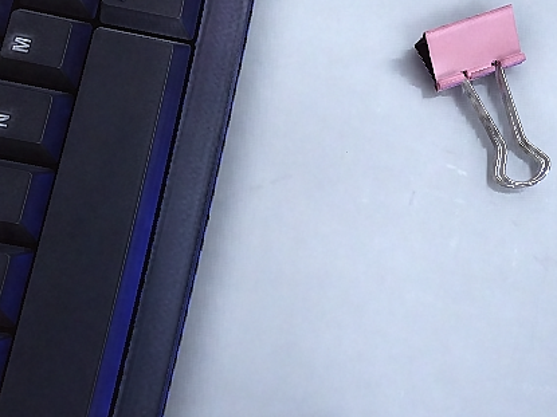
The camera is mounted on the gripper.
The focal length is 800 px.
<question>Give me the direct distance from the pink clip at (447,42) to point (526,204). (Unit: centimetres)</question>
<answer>Around 4.8 cm.</answer>
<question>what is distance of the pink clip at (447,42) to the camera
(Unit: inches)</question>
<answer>Depth: 8.2 in.</answer>
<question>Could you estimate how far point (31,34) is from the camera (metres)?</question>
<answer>0.189 m, roughly.</answer>
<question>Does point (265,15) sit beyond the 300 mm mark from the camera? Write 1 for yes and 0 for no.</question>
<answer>0</answer>
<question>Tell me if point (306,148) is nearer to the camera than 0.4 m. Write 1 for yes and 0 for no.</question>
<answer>1</answer>
